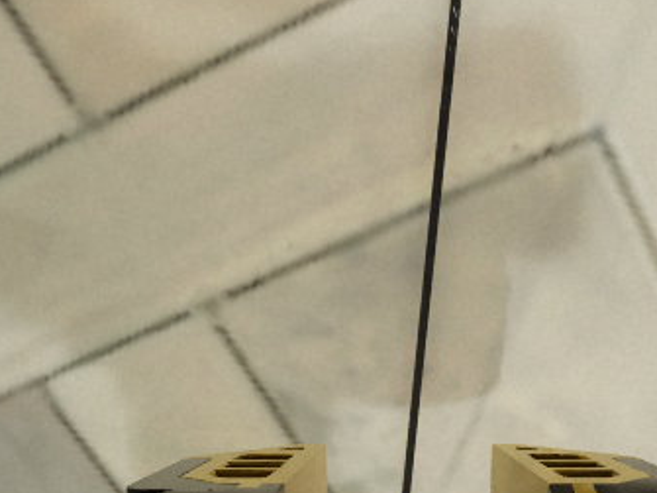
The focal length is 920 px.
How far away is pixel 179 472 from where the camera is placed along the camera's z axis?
16.7 centimetres

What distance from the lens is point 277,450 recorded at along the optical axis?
0.197 metres

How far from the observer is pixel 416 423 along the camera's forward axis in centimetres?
25.6

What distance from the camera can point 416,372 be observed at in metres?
0.249

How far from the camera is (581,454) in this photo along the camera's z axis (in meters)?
0.186

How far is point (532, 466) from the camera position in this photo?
0.556 feet

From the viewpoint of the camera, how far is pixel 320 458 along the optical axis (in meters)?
0.203

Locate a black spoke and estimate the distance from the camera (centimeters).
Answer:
[436,191], 22.5 centimeters

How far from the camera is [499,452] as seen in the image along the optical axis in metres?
0.200
